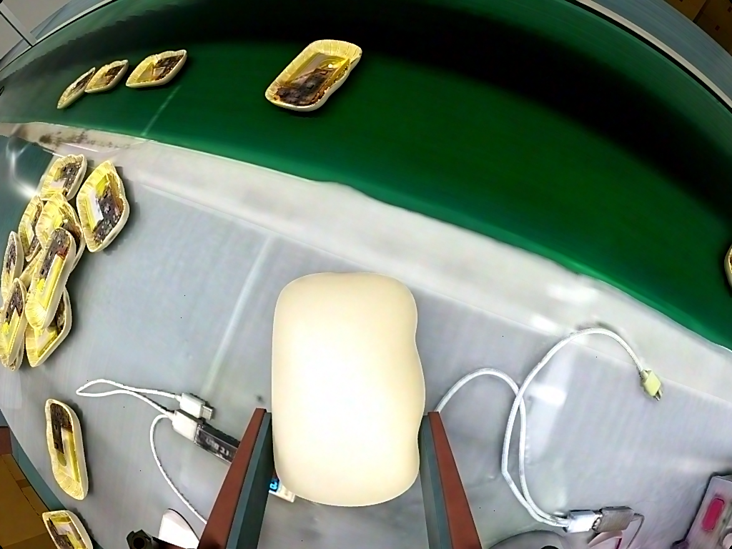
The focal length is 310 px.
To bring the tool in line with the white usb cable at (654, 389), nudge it right.
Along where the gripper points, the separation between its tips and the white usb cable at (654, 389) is 2 centimetres.
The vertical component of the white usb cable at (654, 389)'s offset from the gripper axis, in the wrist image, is 3 centimetres down.
